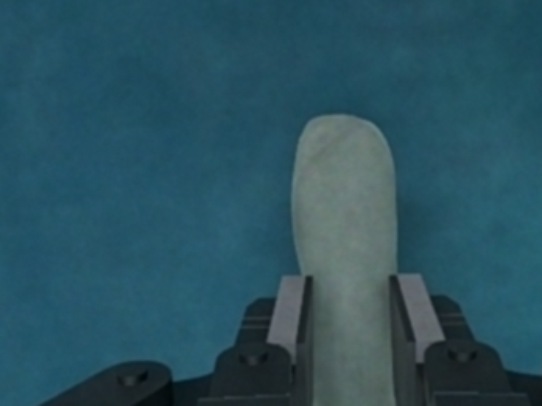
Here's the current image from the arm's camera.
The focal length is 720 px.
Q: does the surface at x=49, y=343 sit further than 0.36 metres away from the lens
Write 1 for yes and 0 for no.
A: 0
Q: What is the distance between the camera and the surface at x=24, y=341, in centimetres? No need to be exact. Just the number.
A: 21
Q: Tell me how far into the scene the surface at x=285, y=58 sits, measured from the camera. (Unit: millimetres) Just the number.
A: 214
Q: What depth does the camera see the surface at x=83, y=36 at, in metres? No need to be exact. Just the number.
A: 0.22
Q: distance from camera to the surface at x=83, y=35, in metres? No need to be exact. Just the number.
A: 0.22
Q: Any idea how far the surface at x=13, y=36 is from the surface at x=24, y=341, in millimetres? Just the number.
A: 88
